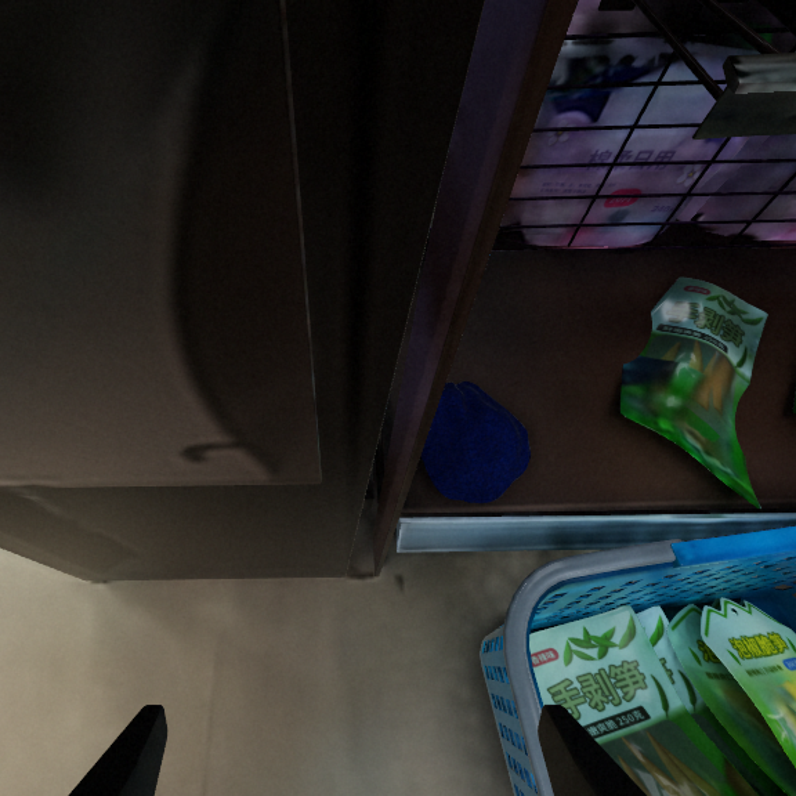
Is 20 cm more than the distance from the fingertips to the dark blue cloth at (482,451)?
no

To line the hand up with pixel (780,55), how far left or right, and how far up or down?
18.1 cm right, 17.2 cm up

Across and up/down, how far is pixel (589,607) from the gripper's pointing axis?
22.4 cm right, 21.9 cm down

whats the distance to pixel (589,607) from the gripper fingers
40.5 cm

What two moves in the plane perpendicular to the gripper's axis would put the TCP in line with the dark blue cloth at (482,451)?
12.2 cm right, 7.9 cm down

